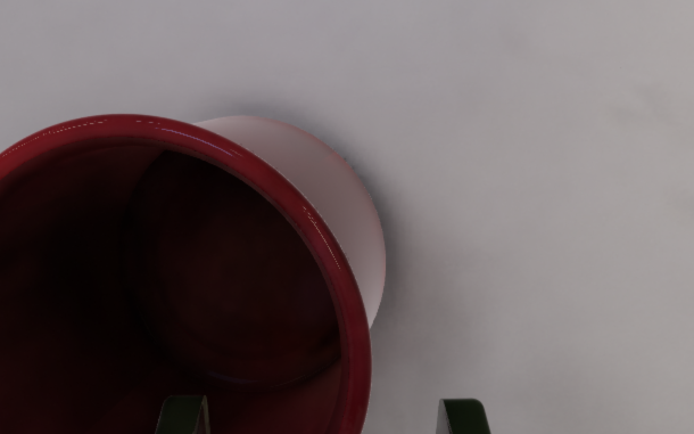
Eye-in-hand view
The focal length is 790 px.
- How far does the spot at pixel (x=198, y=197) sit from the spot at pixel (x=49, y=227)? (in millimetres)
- 55 mm
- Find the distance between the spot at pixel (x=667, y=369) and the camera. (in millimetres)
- 236 mm
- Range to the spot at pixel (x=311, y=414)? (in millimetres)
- 209 mm
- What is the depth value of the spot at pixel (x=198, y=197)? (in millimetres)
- 247 mm
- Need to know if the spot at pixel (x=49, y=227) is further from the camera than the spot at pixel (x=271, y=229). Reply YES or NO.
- NO
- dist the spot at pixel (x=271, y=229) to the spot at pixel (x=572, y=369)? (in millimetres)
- 101 mm
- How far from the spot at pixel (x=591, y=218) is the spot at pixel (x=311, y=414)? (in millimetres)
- 98 mm
